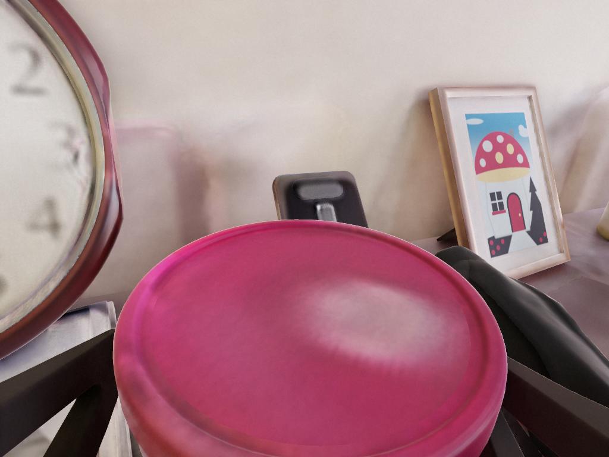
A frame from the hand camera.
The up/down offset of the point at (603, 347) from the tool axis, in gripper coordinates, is 5.2 inches down.
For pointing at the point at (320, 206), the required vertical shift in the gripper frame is down.
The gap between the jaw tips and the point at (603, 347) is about 12.4 inches.
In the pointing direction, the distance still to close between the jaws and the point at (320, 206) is 6.7 inches.
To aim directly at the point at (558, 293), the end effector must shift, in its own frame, down.
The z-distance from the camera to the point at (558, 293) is 14.1 inches.
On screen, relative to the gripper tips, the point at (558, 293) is higher.
